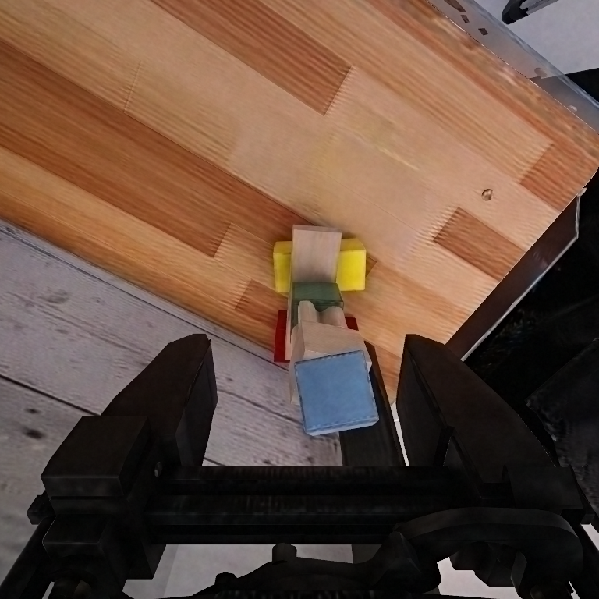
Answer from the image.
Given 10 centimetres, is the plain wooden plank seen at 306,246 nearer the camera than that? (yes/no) No
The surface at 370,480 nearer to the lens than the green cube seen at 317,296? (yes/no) Yes
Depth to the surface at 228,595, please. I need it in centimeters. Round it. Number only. 5
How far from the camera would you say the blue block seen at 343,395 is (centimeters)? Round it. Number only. 15
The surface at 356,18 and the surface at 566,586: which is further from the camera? surface at 356,18
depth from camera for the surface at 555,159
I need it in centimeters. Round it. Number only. 24
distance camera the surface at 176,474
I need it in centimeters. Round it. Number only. 7
